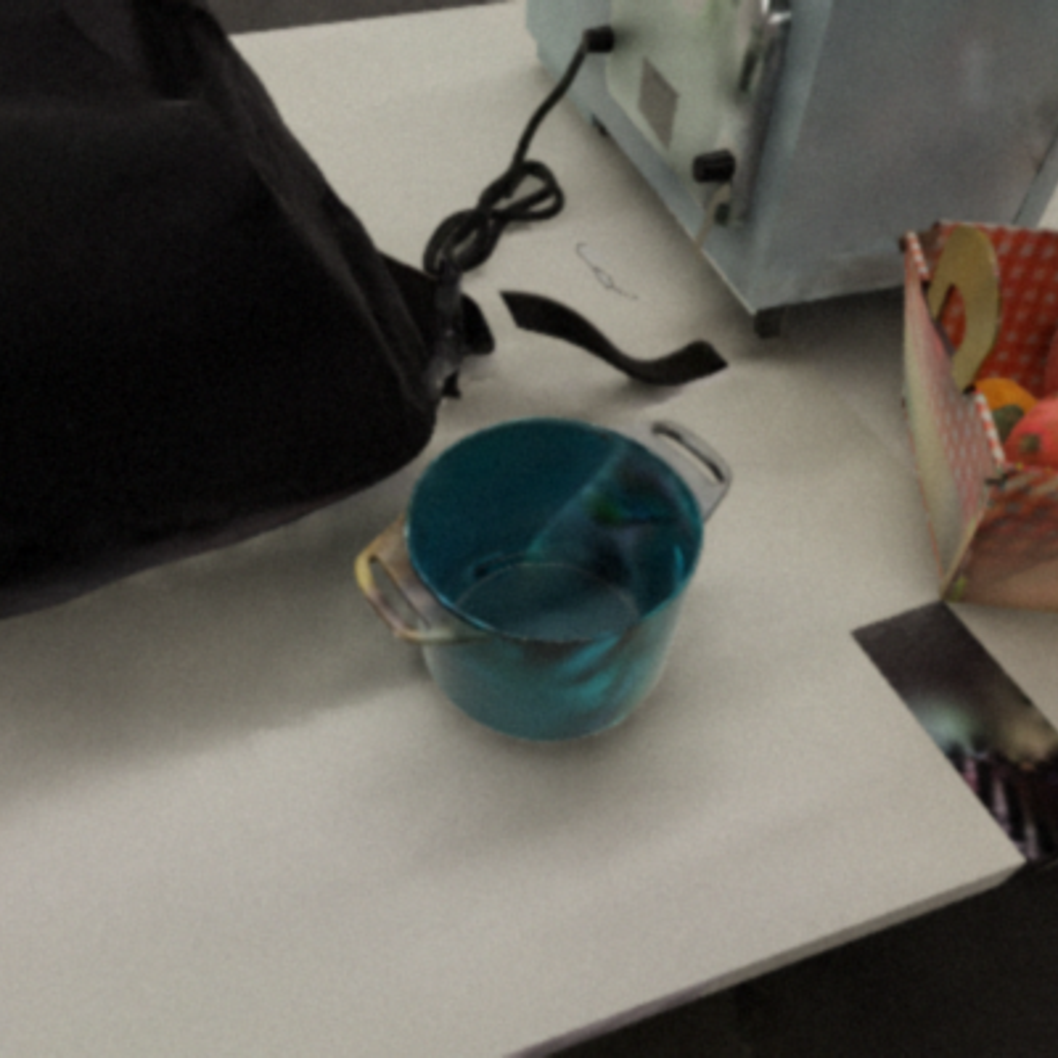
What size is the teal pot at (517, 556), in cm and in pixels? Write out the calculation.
Actual size ≈ 14.2 cm
Edge pixels: (449, 697), (659, 420)
Size in pixels = √((659 - 449)² + (697 - 420)²) = 348 px
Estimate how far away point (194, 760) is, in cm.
36.0
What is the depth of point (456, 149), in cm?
70.6
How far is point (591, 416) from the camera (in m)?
0.50
